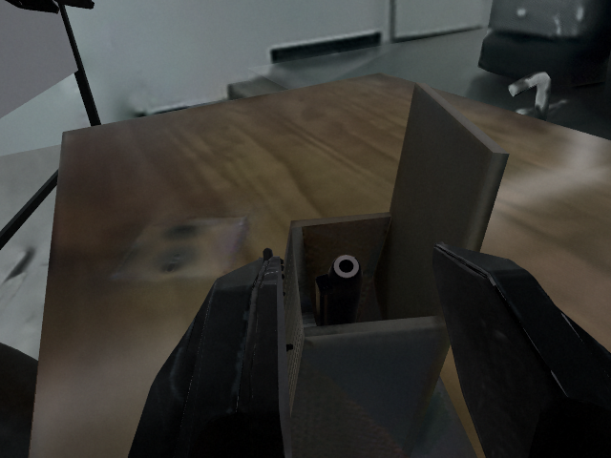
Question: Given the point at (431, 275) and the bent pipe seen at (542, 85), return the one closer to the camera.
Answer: point at (431, 275)

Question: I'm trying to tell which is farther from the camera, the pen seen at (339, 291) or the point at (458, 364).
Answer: pen seen at (339, 291)

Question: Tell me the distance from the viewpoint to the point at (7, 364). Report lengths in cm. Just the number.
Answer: 40.8

